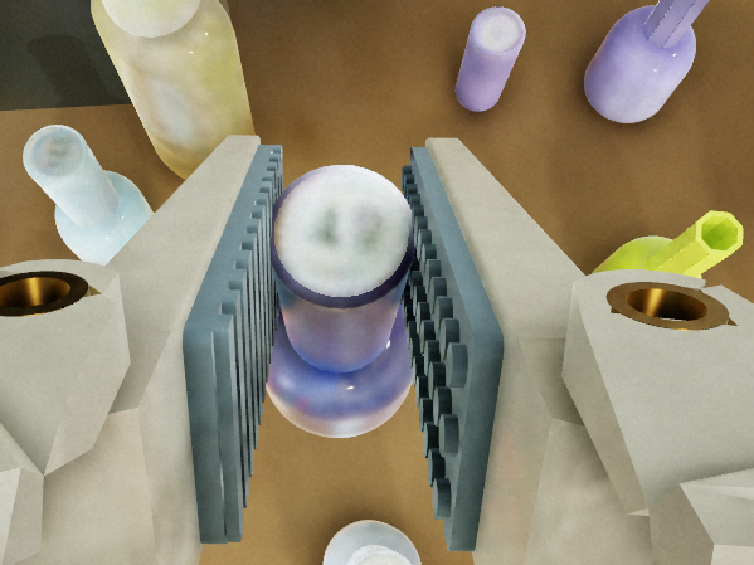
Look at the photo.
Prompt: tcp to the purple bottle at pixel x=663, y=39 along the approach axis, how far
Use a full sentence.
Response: In the pointing direction, the distance still to close between the jaws and the purple bottle at pixel x=663, y=39 is 0.167 meters.

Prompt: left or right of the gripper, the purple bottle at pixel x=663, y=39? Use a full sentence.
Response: Compared with the jaws, the purple bottle at pixel x=663, y=39 is off to the right.

